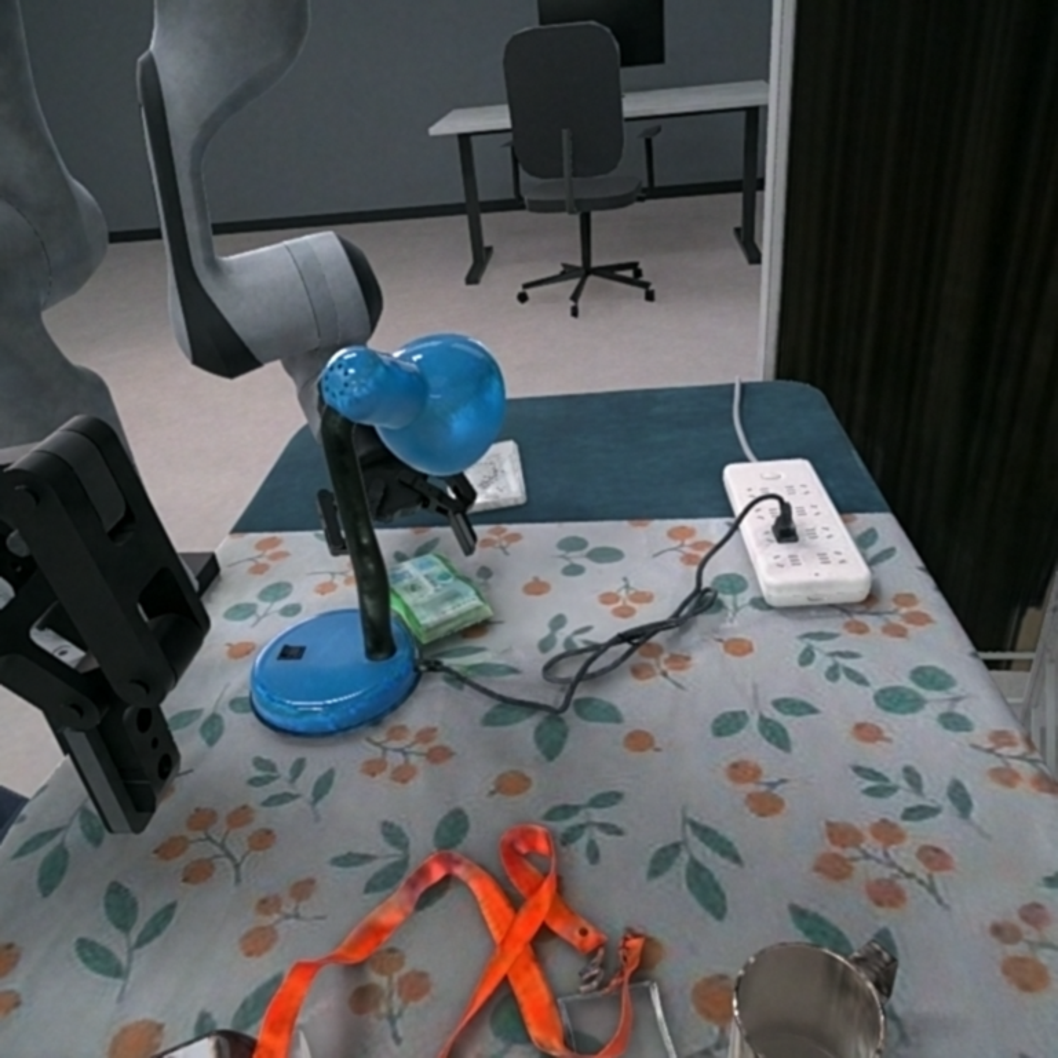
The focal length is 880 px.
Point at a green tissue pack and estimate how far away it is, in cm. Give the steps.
Location: (438, 591)
Endpoints: (395, 610), (467, 581)
Span in pixels = sqrt((467 - 395)^2 + (610 - 581)^2) = 78 px
Physical span: about 7.1 cm
Depth = focal length * physical span / span in pixels = 880 * 7.1 / 78 = 80.1 cm
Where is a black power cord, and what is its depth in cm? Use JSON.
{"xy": [674, 621], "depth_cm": 74.1}
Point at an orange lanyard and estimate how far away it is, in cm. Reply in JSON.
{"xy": [554, 914], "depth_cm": 53.6}
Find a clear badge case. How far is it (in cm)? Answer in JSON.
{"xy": [591, 1029], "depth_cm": 47.5}
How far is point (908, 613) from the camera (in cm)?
75.8
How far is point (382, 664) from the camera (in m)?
0.721
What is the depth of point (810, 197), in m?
1.169
